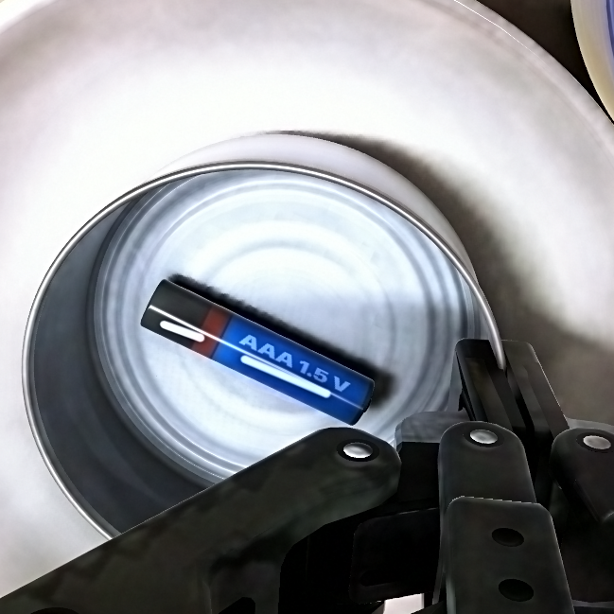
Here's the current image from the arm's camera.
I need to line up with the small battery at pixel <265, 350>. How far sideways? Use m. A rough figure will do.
left 0.04 m
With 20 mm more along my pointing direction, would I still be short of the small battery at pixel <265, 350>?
no
